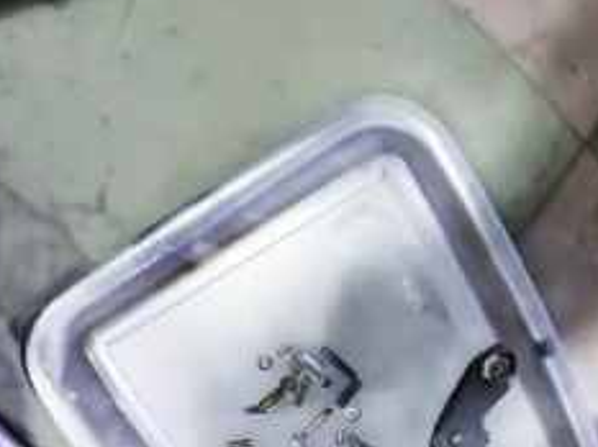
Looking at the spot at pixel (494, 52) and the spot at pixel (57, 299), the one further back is the spot at pixel (494, 52).
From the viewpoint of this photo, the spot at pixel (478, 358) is 20.7 cm away.
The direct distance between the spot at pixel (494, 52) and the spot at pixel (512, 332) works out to 13.8 cm.
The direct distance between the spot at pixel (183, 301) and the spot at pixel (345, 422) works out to 9.3 cm.
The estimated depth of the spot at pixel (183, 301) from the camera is 20.7 cm.
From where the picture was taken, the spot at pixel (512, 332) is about 21.4 cm away.
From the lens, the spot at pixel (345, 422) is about 21.2 cm away.
